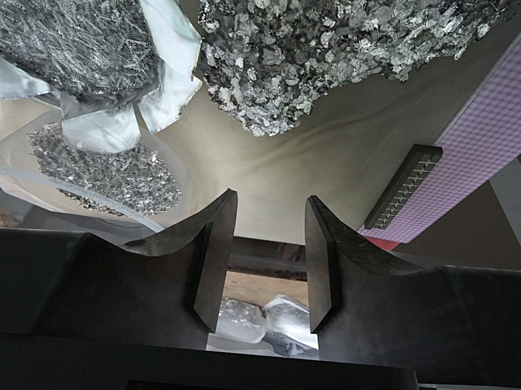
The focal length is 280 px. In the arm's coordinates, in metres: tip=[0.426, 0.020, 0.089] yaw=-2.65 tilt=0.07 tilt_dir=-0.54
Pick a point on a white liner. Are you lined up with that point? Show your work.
White liner: at (171, 43)
Where the gripper would land: (277, 128)
Error right in the picture ≈ -0.047 m
Error up in the picture ≈ 0.057 m
Picture right, in the arm's axes = (cos(yaw), sin(yaw)) = (cos(-2.65), sin(-2.65)) = (-0.882, -0.472)
Picture up, in the arm's axes = (-sin(yaw), cos(yaw)) = (0.472, -0.882)
Move = error right × picture right + error up × picture up = -0.047 × (-0.882, -0.472) + 0.057 × (0.472, -0.882) = (0.068, -0.028) m
New position = tip + move = (0.426, 0.020) + (0.068, -0.028) = (0.494, -0.008) m
Distance to move = √(0.068² + (-0.028)²) = 0.074 m
Lined up (within 0.02 m)? 0.074 ≥ 0.02, so no
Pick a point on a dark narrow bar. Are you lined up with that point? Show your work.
Dark narrow bar: at (394, 194)
Where the gripper would land: (277, 128)
Error right in the picture ≈ 0.088 m
Error up in the picture ≈ -0.048 m
Picture right, in the arm's axes = (cos(yaw), sin(yaw)) = (cos(-2.65), sin(-2.65)) = (-0.882, -0.472)
Picture up, in the arm's axes = (-sin(yaw), cos(yaw)) = (0.472, -0.882)
Move = error right × picture right + error up × picture up = 0.088 × (-0.882, -0.472) + (-0.048) × (0.472, -0.882) = (-0.100, 0.001) m
New position = tip + move = (0.426, 0.020) + (-0.100, 0.001) = (0.326, 0.021) m
Distance to move = √((-0.100)² + 0.001²) = 0.100 m
Lined up (within 0.02 m)? 0.100 ≥ 0.02, so no
